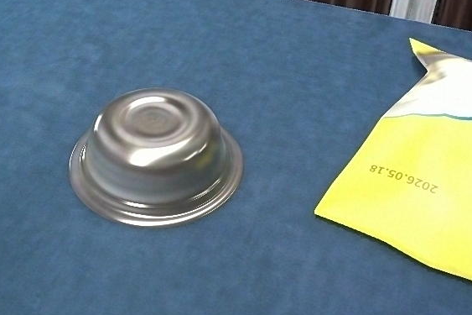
Operator: How wide do my fingers need to spread to hold the silver metal bowl? In centimetres, please. Roughly is fine. Tell me briefly.
Robot: That'd be about 11 cm.
Operator: How far is the silver metal bowl from where the picture was taken? In centimetres, please. Roughly is fine. Tell me briefly.
Robot: The camera is 46 cm from the silver metal bowl.
